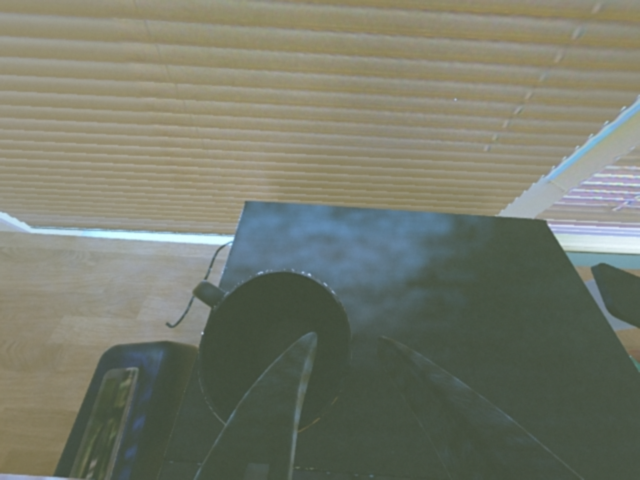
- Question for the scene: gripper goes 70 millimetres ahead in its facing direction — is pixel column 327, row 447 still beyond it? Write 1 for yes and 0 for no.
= 0
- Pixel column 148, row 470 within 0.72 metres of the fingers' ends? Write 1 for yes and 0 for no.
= 1
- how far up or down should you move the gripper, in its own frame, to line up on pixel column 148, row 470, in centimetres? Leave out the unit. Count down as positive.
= 19.4
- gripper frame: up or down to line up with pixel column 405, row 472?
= down
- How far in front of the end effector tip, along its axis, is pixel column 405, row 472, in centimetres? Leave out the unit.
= 3.2
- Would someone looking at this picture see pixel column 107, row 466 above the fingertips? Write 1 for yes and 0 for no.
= 0
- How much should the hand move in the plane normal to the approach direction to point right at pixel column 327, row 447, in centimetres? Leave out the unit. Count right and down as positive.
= [-1.2, 9.9]
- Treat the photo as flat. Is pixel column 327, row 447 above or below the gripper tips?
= below
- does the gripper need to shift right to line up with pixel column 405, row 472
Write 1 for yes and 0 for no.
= 1
